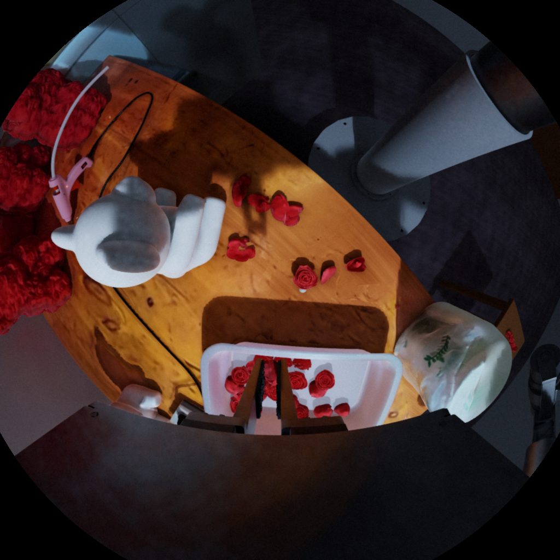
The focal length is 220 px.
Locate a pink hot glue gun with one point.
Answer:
[68,186]

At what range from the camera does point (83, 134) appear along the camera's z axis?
249 mm

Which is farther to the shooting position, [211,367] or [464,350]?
[211,367]

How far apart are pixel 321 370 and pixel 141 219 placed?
331 mm

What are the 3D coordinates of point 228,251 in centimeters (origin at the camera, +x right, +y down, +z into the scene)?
(-7.2, -4.1, 30.4)

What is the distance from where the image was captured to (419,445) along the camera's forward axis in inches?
1.98

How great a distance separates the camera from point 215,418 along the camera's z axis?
79 millimetres

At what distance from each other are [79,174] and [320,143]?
29.11 inches

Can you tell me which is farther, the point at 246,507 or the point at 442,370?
the point at 442,370

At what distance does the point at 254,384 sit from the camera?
4.94 inches

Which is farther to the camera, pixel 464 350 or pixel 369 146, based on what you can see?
pixel 369 146

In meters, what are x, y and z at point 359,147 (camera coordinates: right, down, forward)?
(0.295, -0.492, 0.676)

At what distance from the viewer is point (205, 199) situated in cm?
26.3

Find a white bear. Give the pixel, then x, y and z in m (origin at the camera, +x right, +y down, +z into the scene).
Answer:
(132, 244), at (-0.106, -0.026, 0.133)

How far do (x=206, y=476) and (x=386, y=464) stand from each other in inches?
2.17

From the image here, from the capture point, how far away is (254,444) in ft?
0.20

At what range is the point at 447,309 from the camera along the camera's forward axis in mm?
272

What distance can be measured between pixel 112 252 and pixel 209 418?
118 mm

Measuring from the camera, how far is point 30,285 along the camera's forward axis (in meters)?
0.22
